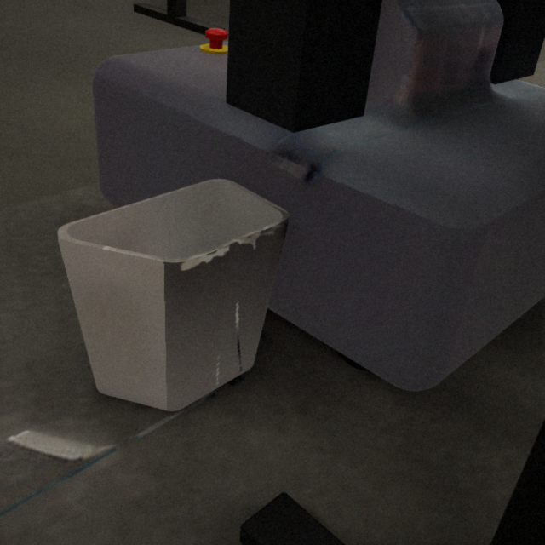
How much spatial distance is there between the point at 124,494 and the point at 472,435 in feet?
1.511

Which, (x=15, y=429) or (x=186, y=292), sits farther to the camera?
(x=15, y=429)

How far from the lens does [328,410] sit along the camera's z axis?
0.867 metres

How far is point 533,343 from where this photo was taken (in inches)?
40.86

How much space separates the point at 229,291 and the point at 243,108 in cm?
26.6

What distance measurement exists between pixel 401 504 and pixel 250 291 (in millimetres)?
319

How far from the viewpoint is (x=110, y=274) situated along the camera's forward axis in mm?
721

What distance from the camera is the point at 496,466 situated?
80.8cm

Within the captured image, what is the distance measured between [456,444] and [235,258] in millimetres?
387

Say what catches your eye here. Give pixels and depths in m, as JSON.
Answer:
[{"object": "bin", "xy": [152, 329], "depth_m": 0.757}]

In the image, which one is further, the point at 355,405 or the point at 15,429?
the point at 355,405

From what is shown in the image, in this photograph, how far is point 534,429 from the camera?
2.851 feet

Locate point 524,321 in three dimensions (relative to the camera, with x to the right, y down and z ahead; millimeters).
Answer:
(438, 85, 1090)

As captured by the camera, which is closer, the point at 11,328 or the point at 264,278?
the point at 264,278

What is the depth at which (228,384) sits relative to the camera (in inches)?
35.25

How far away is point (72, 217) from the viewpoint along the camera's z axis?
4.173ft

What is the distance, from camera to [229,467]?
77.1 cm

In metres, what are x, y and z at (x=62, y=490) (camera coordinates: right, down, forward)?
(-0.242, 0.252, 0.723)
